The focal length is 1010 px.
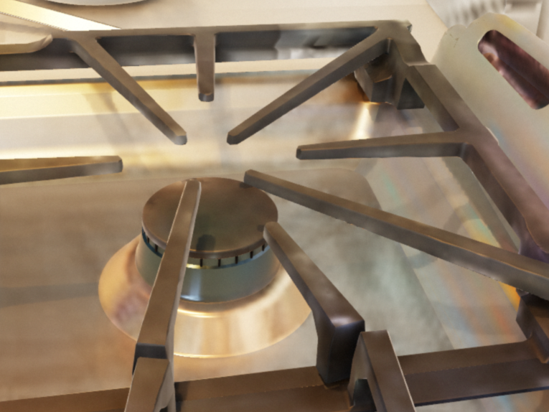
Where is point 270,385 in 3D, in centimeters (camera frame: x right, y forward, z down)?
(-0.2, 38.0, 6.7)

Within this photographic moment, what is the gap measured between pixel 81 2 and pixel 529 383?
0.441m

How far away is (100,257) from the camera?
0.520 metres

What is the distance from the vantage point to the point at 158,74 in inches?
24.81

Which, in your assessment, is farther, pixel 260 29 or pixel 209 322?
pixel 260 29

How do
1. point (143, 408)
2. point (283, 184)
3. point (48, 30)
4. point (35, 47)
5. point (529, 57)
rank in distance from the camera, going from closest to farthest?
point (143, 408) < point (283, 184) < point (529, 57) < point (35, 47) < point (48, 30)

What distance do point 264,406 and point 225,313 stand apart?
0.099 metres

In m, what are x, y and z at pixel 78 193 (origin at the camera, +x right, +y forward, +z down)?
(-0.110, 0.569, -0.007)

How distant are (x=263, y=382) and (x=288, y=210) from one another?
0.638 feet

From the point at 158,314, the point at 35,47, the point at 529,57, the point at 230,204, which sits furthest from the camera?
the point at 35,47

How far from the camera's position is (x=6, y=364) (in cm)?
45.0

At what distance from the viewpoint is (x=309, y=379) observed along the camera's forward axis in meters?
0.384

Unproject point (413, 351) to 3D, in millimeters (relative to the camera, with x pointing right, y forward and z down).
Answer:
(65, 470, 68)

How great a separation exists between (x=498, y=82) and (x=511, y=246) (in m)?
0.098

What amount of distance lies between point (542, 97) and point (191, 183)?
0.194 m

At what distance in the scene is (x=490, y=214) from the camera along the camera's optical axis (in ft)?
1.678

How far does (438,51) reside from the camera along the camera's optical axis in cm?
61.6

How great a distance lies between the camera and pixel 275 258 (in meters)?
0.485

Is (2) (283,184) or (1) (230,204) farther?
(1) (230,204)

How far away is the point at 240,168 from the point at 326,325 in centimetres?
24.1

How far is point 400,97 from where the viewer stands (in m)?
0.575

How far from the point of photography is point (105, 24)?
66.3 cm

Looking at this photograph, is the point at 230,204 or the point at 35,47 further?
the point at 35,47
